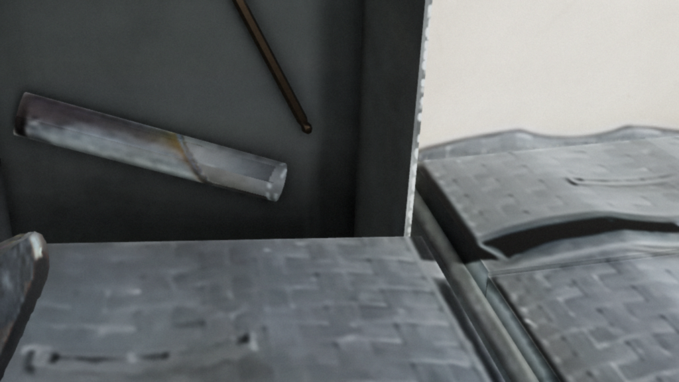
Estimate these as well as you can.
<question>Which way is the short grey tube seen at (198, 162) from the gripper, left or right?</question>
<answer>The side of the gripper that the short grey tube seen at (198, 162) is on is the left.</answer>
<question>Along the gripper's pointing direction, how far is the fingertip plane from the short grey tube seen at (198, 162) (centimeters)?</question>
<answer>In the gripper's forward direction, the gap from the tips to the short grey tube seen at (198, 162) measures 41 cm.</answer>
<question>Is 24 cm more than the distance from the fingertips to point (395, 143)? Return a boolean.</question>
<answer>False</answer>
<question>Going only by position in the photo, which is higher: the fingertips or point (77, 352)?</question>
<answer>In the photo, the fingertips appear higher than point (77, 352).</answer>
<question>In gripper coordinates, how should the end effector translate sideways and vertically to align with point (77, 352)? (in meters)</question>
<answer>The in-plane displacement from the gripper axis to point (77, 352) amounts to 0.11 m to the left and 0.14 m down.</answer>
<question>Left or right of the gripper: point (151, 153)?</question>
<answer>In the photo, point (151, 153) is found to the left of the gripper.</answer>
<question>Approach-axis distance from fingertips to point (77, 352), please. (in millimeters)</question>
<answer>Moving straight along its axis, the tool tip reaches the level of point (77, 352) after 153 mm.</answer>
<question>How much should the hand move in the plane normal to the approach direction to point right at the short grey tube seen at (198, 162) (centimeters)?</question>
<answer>The in-plane displacement from the gripper axis to the short grey tube seen at (198, 162) amounts to 11 cm to the left and 15 cm down.</answer>
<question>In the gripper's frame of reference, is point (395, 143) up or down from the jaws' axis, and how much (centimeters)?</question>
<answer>The gripper's vertical error to point (395, 143), expressed in its own frame, is 11 cm down.</answer>
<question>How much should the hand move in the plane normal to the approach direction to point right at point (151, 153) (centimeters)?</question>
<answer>The sideways and vertical offset from the gripper's axis to point (151, 153) is 14 cm to the left and 14 cm down.</answer>
